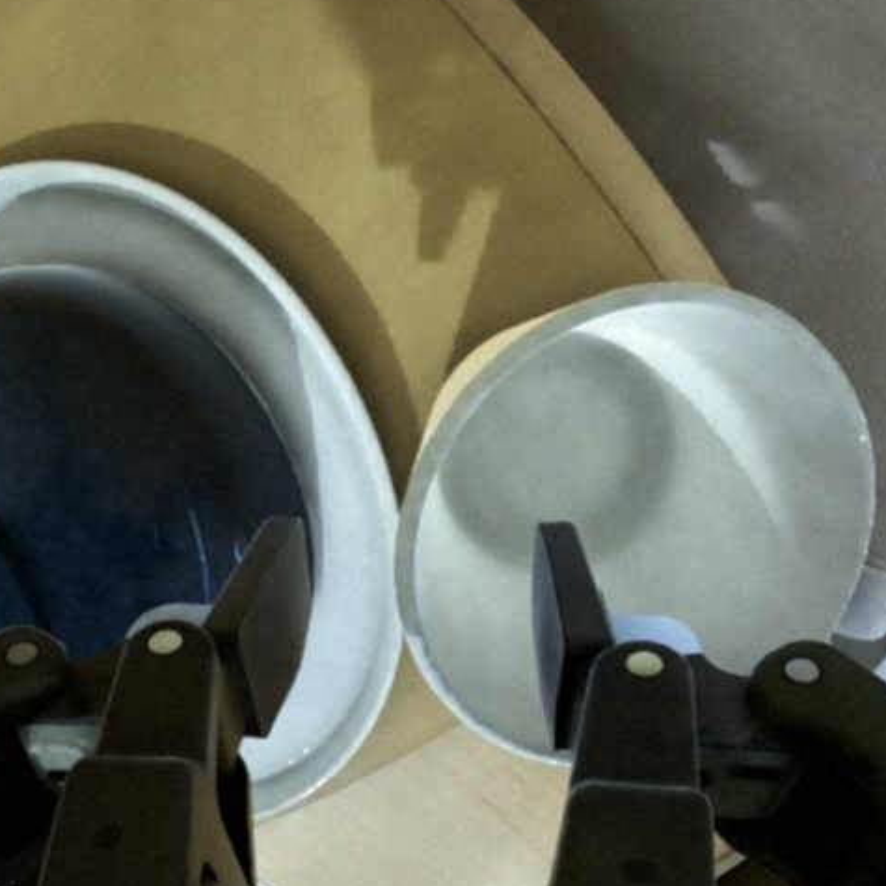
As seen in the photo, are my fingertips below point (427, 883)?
no
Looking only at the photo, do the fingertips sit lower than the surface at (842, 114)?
yes
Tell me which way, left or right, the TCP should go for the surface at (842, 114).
right
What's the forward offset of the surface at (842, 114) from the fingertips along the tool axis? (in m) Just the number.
0.107
